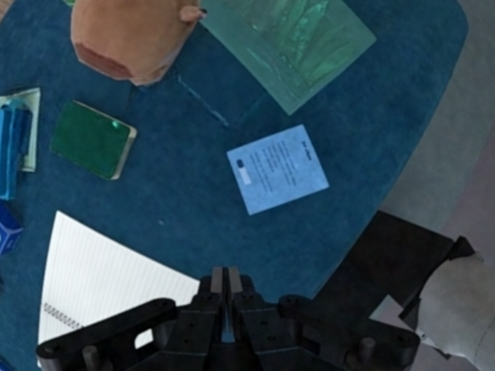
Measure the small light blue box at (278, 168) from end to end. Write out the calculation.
True size ~ 8.9 cm
Endpoints: (238, 183), (316, 155)
Size in the image = sqrt((316 - 238)**2 + (183 - 155)**2) = 83 px
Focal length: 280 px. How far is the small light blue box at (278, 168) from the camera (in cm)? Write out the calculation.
Depth = focal length * true size / size in the image = 280 * 8.9 / 83 = 30.0 cm
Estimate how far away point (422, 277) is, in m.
0.360
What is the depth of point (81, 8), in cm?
17.4
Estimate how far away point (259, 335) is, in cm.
7.4
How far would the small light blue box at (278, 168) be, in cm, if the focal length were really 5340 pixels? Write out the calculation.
Depth = focal length * true size / size in the image = 5340 * 8.9 / 83 = 572.6 cm
